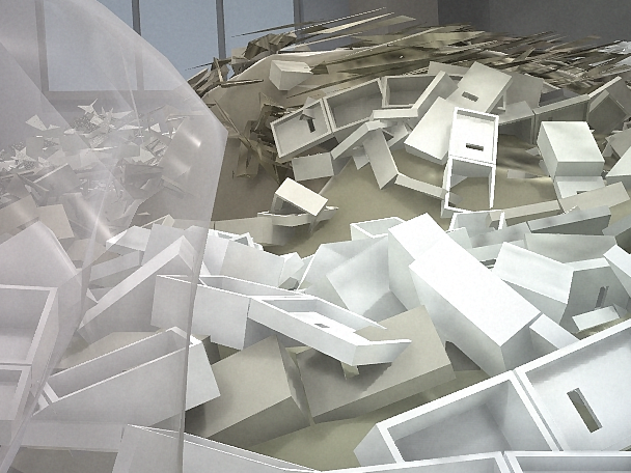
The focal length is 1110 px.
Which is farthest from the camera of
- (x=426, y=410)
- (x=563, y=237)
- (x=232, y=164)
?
(x=232, y=164)

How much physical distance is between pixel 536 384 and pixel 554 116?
304mm

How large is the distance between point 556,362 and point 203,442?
57 mm

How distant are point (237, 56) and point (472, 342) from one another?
434 millimetres

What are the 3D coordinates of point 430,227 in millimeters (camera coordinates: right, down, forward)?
(24, -2, 236)

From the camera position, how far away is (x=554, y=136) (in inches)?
16.30

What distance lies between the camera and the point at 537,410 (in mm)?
167

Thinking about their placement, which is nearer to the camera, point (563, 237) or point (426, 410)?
point (426, 410)

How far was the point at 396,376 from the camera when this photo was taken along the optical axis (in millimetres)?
192

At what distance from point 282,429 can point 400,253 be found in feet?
0.192

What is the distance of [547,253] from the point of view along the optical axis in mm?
300

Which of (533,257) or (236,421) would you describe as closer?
(236,421)

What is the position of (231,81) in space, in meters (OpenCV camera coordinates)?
(-0.043, -0.080, 0.578)

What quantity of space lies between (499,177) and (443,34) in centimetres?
16.9

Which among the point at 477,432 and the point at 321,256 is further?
the point at 321,256

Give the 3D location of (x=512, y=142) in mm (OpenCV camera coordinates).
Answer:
(82, -39, 459)

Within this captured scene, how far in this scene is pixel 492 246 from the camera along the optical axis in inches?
11.02

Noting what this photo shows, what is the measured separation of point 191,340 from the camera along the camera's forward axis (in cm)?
18.9

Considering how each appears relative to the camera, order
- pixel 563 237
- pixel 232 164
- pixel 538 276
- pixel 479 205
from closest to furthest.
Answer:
pixel 538 276 → pixel 563 237 → pixel 479 205 → pixel 232 164

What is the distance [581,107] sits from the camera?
46.1 cm

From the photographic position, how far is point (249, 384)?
19.4 centimetres

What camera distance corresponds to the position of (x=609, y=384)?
17.5 centimetres

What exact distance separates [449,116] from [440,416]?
285 millimetres
